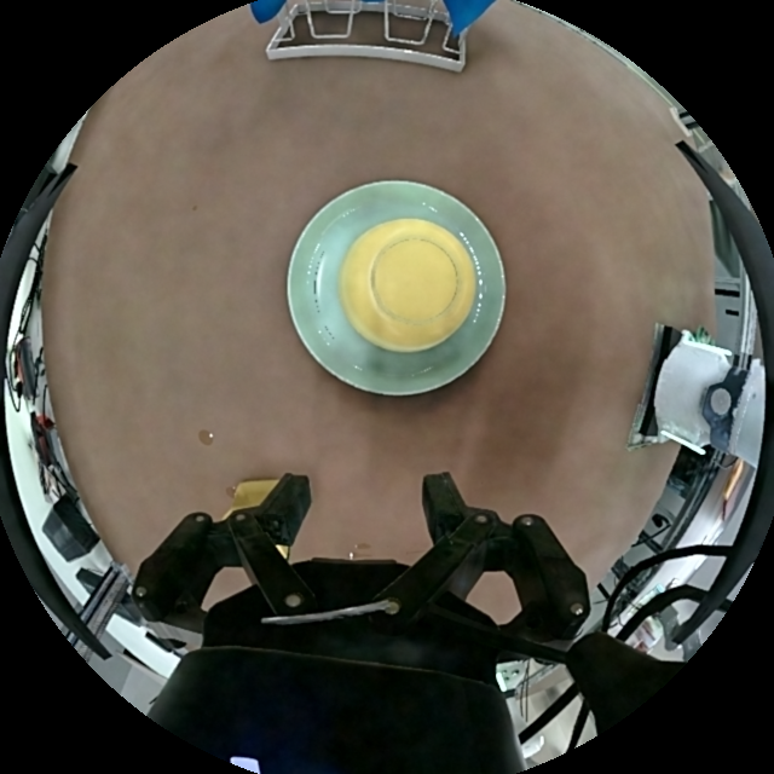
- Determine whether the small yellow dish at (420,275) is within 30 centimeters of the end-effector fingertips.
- yes
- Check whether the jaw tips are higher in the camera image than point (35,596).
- yes
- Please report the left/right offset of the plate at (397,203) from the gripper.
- 2.2 centimeters to the right
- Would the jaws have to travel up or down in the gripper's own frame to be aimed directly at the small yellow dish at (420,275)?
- up
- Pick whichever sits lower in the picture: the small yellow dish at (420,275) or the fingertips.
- the fingertips
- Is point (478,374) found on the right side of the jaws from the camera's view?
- yes
